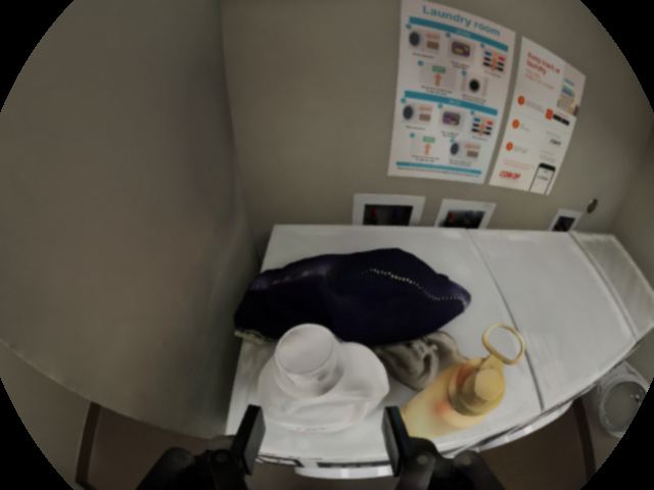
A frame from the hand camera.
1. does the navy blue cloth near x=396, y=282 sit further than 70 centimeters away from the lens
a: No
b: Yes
a
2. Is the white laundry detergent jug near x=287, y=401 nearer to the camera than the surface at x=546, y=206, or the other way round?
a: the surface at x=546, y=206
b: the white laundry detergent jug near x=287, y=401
b
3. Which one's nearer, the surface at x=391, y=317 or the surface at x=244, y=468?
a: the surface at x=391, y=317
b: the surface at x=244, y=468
b
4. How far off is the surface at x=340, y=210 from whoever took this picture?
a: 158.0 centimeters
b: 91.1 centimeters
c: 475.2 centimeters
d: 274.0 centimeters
b
